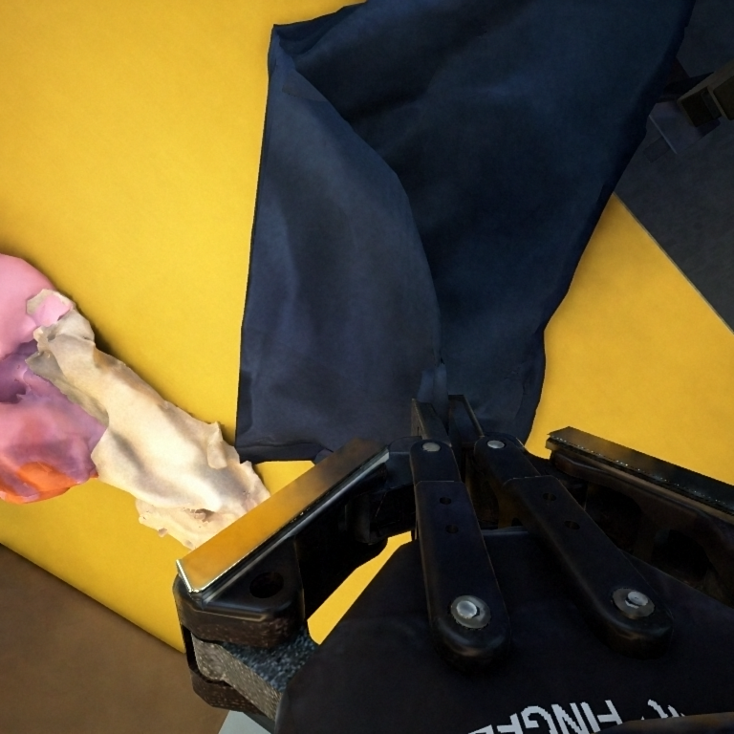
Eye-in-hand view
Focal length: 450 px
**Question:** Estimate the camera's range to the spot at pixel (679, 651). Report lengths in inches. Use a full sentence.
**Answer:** In camera coordinates, the spot at pixel (679, 651) has a depth of 2.7 in.

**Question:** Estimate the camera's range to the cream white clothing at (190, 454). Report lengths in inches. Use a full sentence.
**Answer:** In camera coordinates, the cream white clothing at (190, 454) has a depth of 14.8 in.

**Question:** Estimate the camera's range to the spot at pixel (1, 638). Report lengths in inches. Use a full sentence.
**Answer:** In camera coordinates, the spot at pixel (1, 638) has a depth of 22.0 in.

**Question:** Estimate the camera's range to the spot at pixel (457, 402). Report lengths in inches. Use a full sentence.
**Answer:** In camera coordinates, the spot at pixel (457, 402) has a depth of 6.2 in.

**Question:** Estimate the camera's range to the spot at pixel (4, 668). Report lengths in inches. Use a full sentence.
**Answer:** In camera coordinates, the spot at pixel (4, 668) has a depth of 21.4 in.

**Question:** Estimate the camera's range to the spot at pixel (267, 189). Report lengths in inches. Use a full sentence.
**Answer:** In camera coordinates, the spot at pixel (267, 189) has a depth of 6.8 in.

